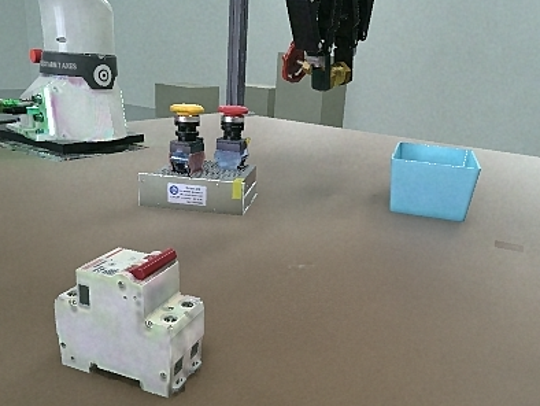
Q: Please determine how far apart the silver power supply at 200,192 and the white circuit breaker at 126,307 are. I need it in cm.
A: 31.7cm.
Q: Estimate the camera's range to the silver power supply at 200,192. I need it in cm.
A: 57.2cm.
Q: Between the blue box at 450,180 and the red button at 235,144, what's the distance in cm?
A: 26.7cm.
Q: I'm wondering how far the point at 414,157 is from the yellow button at 189,150. I need it in cm.
A: 34.5cm.
Q: Find the depth of the yellow button at 189,150. I need it in cm.
A: 57.2cm.
Q: Which sits in front relative to the camera, the point at 158,301 or the blue box at 450,180?
A: The point at 158,301.
